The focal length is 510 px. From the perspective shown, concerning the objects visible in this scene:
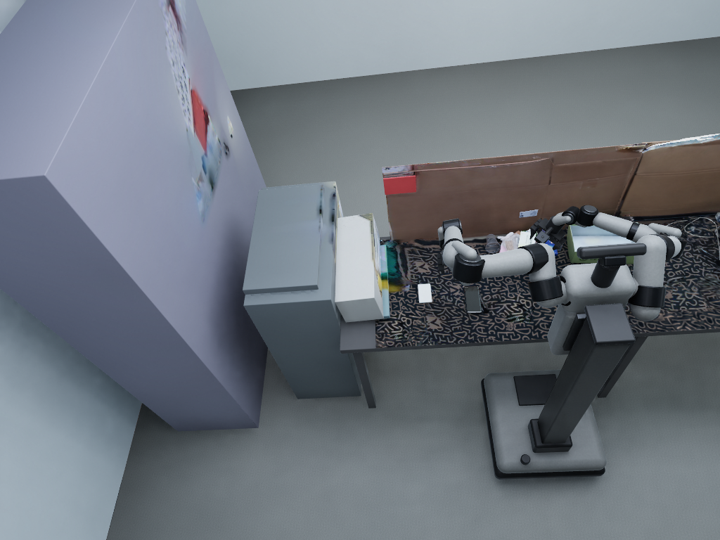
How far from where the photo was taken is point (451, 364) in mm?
2789

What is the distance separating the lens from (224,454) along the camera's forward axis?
265.1cm

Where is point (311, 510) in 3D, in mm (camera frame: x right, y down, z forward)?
(-231, 1151, 2440)

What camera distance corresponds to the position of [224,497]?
2.524 m

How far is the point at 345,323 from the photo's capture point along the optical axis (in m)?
2.168

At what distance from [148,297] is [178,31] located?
3.701 ft

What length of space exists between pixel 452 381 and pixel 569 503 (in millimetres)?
774

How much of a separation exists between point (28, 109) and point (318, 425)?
75.65 inches

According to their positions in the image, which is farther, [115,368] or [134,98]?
[115,368]

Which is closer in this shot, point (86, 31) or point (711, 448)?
point (86, 31)

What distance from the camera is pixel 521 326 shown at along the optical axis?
2.056 m

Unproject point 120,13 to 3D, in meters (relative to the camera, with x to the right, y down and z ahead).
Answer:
(-0.797, -0.855, 1.694)

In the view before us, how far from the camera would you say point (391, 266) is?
90.83 inches

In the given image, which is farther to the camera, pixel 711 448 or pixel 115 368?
pixel 711 448

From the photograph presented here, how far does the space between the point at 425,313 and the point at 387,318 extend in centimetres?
15.9

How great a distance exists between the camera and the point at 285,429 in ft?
8.818

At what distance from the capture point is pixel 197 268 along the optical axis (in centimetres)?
207.8
